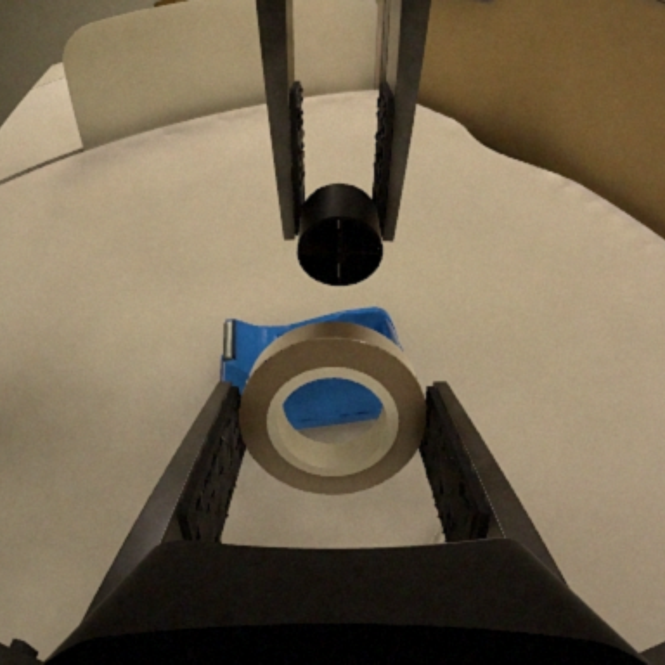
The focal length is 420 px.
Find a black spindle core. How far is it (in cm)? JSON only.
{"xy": [340, 257], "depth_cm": 12.6}
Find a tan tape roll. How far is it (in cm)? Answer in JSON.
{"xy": [276, 371], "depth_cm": 10.6}
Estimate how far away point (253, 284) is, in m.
0.30
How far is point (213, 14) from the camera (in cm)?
49.4
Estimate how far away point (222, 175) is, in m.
0.43
